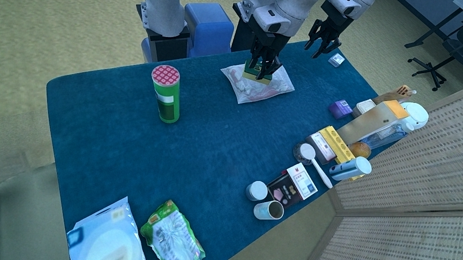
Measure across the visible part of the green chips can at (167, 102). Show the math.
Physical size ≈ 6.1 cm
Edge pixels: (157, 102), (179, 102)
Apparent size = 179 - 157 = 22 px
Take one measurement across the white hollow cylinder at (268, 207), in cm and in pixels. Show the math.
Physical size ≈ 4.5 cm
Edge pixels: (268, 201), (268, 219)
Apparent size = 219 - 201 = 18 px
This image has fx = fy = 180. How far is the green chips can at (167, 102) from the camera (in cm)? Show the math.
Distance = focal length * physical size / apparent size = 180 * 6.1 / 22 = 49.9 cm
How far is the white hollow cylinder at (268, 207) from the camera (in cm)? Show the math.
Distance = focal length * physical size / apparent size = 180 * 4.5 / 18 = 45.0 cm
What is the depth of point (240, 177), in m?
0.577
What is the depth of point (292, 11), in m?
0.416
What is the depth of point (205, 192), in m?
0.528
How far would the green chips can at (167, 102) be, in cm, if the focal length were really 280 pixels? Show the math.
Distance = focal length * physical size / apparent size = 280 * 6.1 / 22 = 77.6 cm
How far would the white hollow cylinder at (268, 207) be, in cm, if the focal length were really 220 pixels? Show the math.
Distance = focal length * physical size / apparent size = 220 * 4.5 / 18 = 55.0 cm
